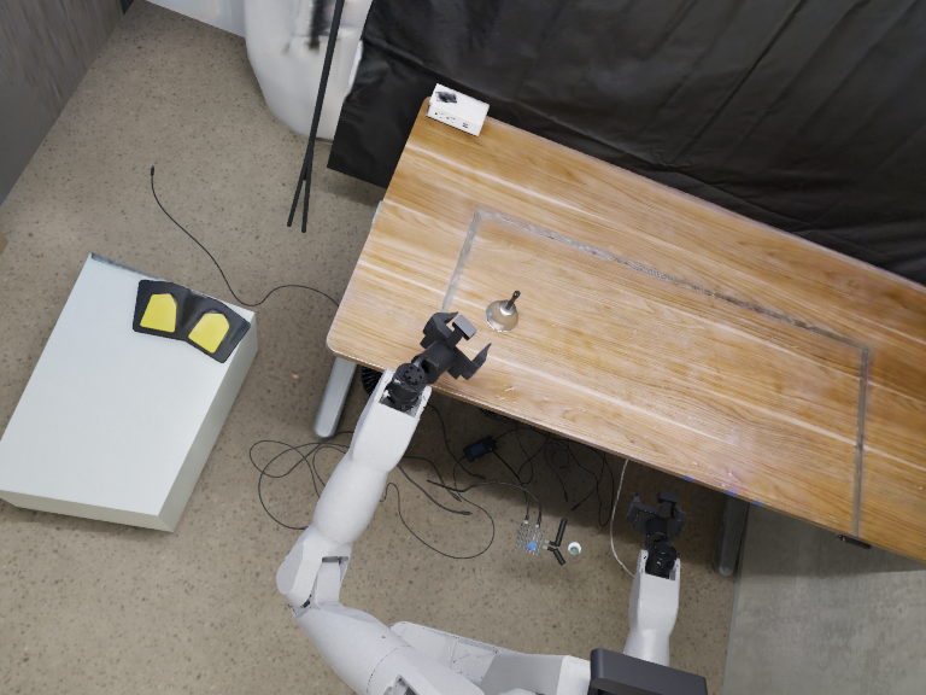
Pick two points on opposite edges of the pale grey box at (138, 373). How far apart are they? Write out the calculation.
Physical size ≈ 68.1 cm
Opposite edges: (73, 516), (179, 286)
Size in pixels = √((179 − 73)² + (516 − 286)²) = 253 px
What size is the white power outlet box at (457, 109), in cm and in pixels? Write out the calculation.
Physical size ≈ 13.7 cm
Opposite edges: (430, 99), (483, 120)
Size in pixels = √((483 − 430)² + (120 − 99)²) = 57 px
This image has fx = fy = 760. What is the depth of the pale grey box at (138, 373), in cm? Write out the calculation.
Distance = focal length × physical size ÷ size in pixels = 760 × 68.1 ÷ 253 = 204.6 cm
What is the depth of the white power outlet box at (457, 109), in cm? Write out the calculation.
Distance = focal length × physical size ÷ size in pixels = 760 × 13.7 ÷ 57 = 182.7 cm
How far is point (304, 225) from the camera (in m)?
2.628
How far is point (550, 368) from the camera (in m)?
1.715
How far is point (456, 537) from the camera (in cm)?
240.7
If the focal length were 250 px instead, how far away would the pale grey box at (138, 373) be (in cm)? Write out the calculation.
Distance = focal length × physical size ÷ size in pixels = 250 × 68.1 ÷ 253 = 67.3 cm
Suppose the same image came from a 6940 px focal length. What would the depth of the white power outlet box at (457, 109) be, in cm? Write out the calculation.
Distance = focal length × physical size ÷ size in pixels = 6940 × 13.7 ÷ 57 = 1668.0 cm
